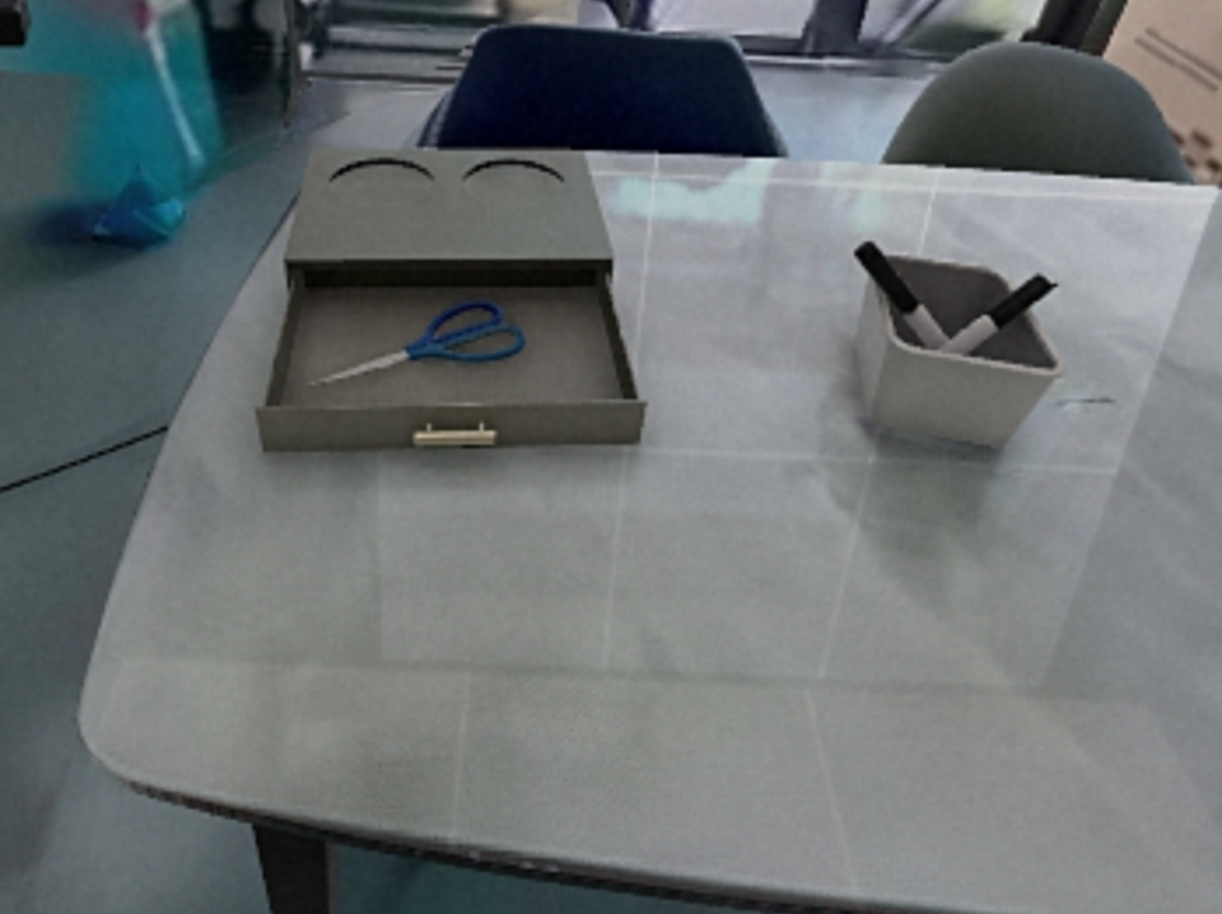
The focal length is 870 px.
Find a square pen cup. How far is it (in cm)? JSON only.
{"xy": [915, 400], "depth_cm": 55.2}
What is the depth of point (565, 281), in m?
0.681
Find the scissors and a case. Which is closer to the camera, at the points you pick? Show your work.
Scissors: at (425, 344), depth ≈ 61.1 cm
Case: at (386, 218), depth ≈ 67.3 cm
Compare the depths: 61.1 < 67.3
Closer to the camera: scissors
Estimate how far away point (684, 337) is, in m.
0.645
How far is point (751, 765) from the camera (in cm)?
39.7
